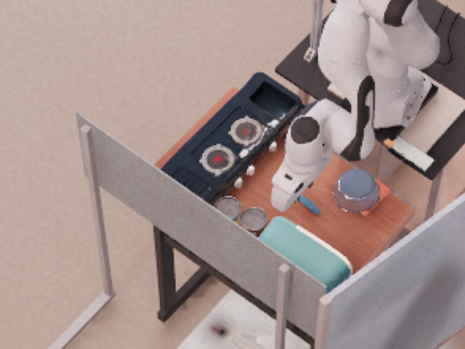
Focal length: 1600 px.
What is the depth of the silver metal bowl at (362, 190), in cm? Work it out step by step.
True span ~ 11.5 cm
Opposite edges: (333, 191), (379, 191)
Span in pixels = 379 - 333 = 46 px
Depth = focal length * true span / span in pixels = 1600 * 11.5 / 46 = 400.0 cm
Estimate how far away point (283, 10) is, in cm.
524.5
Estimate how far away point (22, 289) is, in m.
4.615
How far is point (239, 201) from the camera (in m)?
4.033
